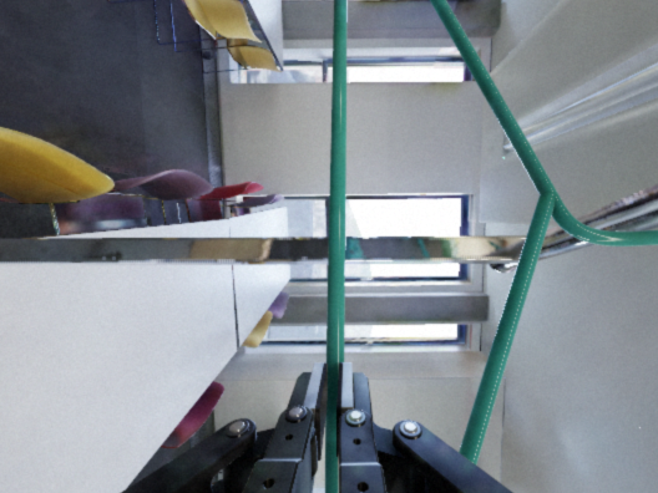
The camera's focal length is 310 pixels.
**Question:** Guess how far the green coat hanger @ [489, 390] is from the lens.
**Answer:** around 0.144 m

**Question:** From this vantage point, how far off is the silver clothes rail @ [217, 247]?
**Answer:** around 0.323 m

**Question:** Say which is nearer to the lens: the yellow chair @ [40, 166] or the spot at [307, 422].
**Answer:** the spot at [307, 422]

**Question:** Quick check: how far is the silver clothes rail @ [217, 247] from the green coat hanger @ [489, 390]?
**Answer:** around 0.266 m

